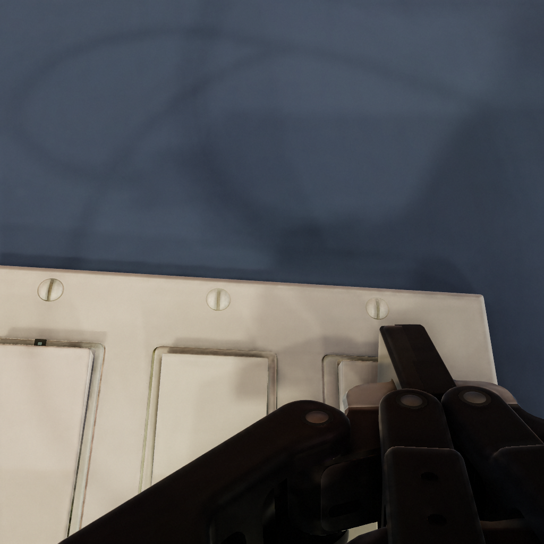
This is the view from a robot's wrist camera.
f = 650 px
Guess how far the point at [457, 388] is from the lens. Don't use digits. five inches
How far away from the viewer does the point at [167, 431] sit? Don't use digits. six inches
The point at [13, 369] — depth? Don't use digits. six inches
the depth at the point at [399, 322]? Don't use digits. seven inches
Give me the depth of the point at [468, 434]. Don't use digits. four inches
What is the true 3D distance from the point at [51, 392] to the point at [468, 434]? Don't use digits. four inches
Is the point at [251, 527] or is the point at [51, 392] the farther one from the camera? the point at [51, 392]
